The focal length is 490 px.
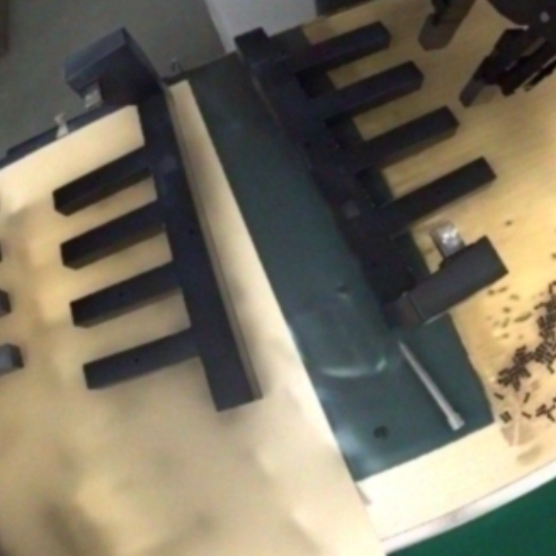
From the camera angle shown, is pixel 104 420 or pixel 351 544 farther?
pixel 104 420

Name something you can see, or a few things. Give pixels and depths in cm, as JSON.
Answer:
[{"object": "dark rack", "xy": [133, 75], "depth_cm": 28.3}]

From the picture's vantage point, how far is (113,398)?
0.29 meters

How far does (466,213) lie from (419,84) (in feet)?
0.30

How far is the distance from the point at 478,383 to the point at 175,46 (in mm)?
1187

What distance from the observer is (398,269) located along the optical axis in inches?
10.15

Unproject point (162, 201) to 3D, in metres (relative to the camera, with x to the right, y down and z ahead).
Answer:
(-0.070, -0.045, 0.288)

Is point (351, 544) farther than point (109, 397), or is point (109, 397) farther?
point (109, 397)

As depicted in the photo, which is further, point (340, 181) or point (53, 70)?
point (53, 70)

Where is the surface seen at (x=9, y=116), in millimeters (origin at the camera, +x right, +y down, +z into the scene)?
(-777, -442, 1218)

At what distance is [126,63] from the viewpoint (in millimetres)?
272

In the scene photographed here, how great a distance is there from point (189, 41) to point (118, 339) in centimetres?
109.3

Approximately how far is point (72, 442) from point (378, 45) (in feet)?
1.09

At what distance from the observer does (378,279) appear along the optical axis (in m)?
0.26

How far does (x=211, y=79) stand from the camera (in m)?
0.33

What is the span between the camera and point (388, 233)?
0.26 m

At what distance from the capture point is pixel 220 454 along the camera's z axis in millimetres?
272

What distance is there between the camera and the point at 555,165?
0.904 ft
